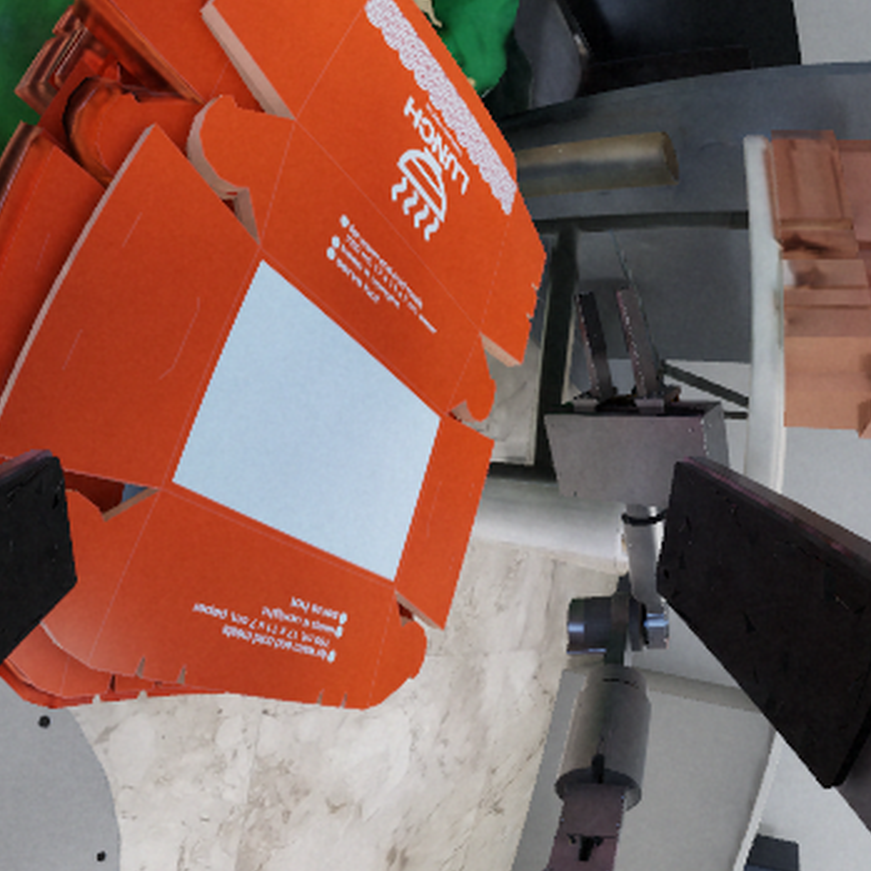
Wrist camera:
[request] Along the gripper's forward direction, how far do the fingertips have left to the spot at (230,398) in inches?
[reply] approximately 6.7 inches
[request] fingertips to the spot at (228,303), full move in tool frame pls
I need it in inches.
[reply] 2.4 inches left, 1.4 inches up and 6.8 inches forward
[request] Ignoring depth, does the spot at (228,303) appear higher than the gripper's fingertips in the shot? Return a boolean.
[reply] true
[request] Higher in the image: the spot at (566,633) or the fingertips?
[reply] the fingertips
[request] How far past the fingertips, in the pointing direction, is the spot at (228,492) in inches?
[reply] approximately 6.4 inches
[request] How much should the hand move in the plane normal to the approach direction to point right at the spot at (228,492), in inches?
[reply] 2.4 inches left and 1.7 inches down
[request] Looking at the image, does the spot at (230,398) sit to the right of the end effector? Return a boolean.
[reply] false
